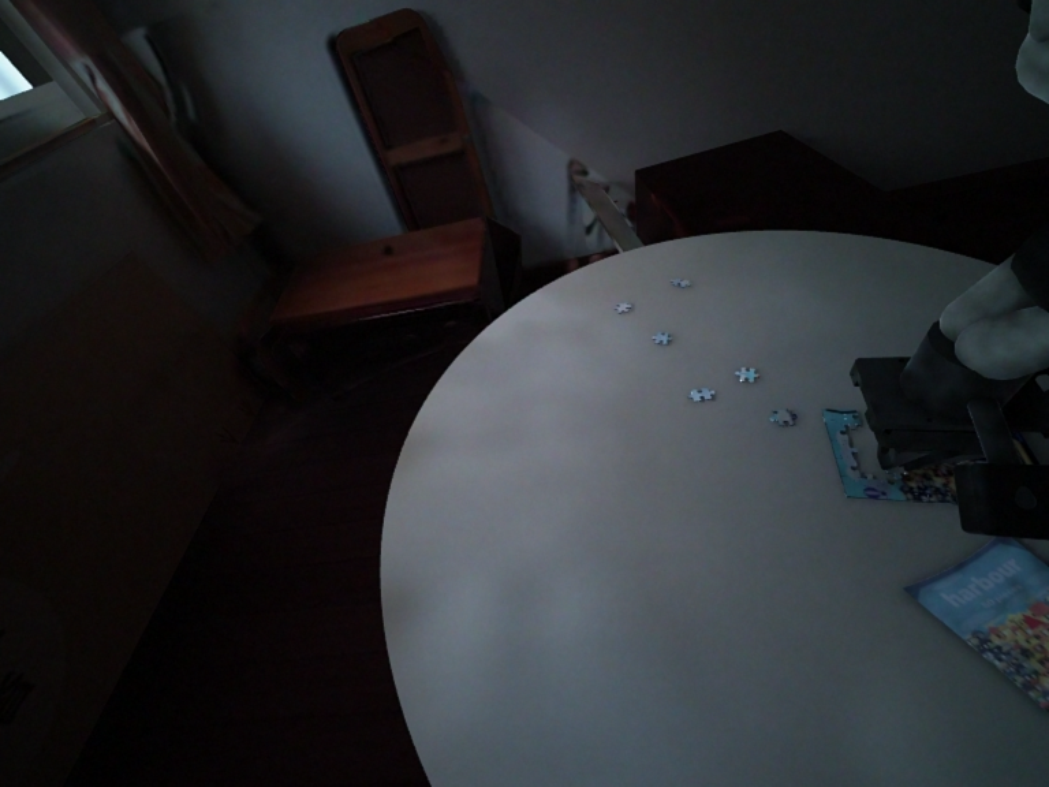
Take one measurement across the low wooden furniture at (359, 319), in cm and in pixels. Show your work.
True size ≈ 90.6 cm
Edge pixels: (256, 342), (518, 284)
Size in pixels = √((518 − 256)² + (342 − 284)²) = 268 px
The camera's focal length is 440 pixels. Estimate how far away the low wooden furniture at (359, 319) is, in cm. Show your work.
Distance from the camera = focal length × true size / size in pixels = 440 × 90.6 / 268 = 148.7 cm
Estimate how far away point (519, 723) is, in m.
0.330
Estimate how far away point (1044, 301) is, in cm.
23.7
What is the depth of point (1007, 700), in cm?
28.2
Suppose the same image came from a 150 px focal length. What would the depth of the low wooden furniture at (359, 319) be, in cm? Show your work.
Distance from the camera = focal length × true size / size in pixels = 150 × 90.6 / 268 = 50.7 cm
